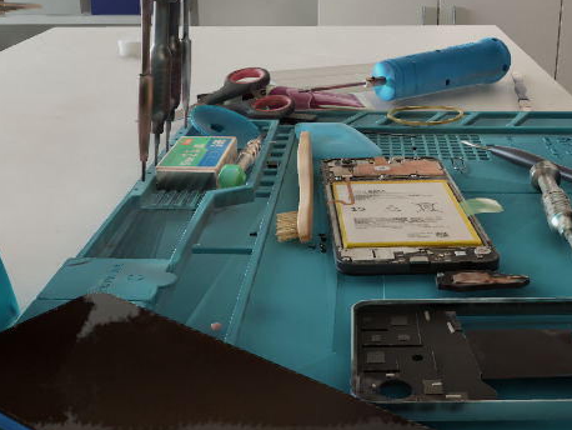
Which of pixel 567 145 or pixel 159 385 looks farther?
pixel 567 145

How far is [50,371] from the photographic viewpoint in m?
0.281

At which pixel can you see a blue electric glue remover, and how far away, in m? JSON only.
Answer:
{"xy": [468, 63], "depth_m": 0.738}

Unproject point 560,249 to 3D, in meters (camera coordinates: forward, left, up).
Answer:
(0.417, -0.132, -0.017)

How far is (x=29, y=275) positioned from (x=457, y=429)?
0.219 m

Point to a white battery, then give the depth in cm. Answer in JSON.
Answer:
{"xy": [410, 208], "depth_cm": 44.8}

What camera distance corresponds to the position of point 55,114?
2.309ft

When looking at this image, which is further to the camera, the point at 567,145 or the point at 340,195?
the point at 567,145

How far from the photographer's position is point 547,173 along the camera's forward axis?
0.483 m

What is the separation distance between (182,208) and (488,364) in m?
0.219

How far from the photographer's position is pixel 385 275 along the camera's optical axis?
0.393 meters

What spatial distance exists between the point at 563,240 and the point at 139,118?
236 mm

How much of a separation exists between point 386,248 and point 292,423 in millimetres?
154

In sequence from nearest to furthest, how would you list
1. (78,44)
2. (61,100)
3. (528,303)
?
(528,303), (61,100), (78,44)

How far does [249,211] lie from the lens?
1.554ft

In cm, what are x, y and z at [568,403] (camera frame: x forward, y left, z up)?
(27.9, -9.1, -6.0)

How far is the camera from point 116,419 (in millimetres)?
259

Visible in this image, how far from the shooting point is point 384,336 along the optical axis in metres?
0.331

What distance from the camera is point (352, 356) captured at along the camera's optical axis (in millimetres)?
308
